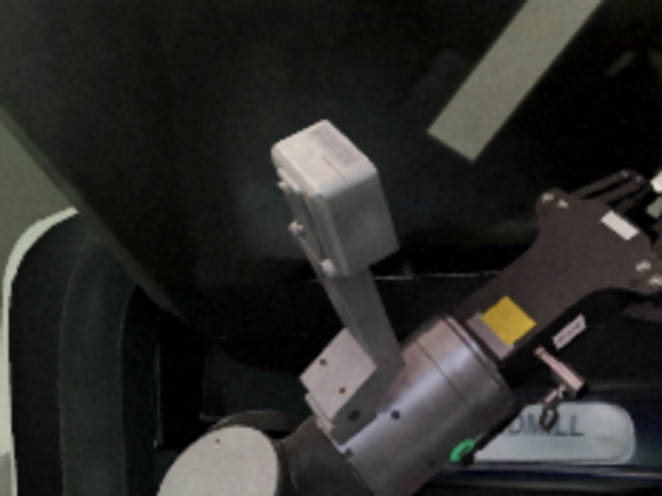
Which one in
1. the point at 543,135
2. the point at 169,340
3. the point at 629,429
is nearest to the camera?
the point at 543,135

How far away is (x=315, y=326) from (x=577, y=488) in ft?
0.832

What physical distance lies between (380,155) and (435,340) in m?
0.141

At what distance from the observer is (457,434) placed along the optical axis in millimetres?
388

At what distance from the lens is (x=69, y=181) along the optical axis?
58.6 cm

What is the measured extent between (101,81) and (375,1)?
175mm

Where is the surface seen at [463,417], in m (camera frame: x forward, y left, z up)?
(0.386, -0.059, -0.075)

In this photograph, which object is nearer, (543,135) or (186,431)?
(543,135)

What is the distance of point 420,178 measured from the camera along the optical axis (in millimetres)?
504

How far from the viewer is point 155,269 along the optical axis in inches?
25.44

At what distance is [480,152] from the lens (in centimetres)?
47.6

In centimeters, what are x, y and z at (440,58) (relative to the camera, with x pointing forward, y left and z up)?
(42.9, -5.5, 9.5)

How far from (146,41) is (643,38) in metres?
0.255

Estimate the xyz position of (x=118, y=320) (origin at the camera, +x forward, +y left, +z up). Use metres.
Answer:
(0.876, 0.199, -0.068)

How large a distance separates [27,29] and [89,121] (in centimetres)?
6.7

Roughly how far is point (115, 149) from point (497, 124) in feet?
0.775

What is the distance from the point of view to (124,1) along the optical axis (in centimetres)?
45.1

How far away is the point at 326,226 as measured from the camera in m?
0.306

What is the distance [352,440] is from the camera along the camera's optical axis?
1.259 feet

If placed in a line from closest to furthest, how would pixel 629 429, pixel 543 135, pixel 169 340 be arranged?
pixel 543 135, pixel 629 429, pixel 169 340

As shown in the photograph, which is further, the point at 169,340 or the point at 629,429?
the point at 169,340

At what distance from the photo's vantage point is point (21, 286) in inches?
79.14
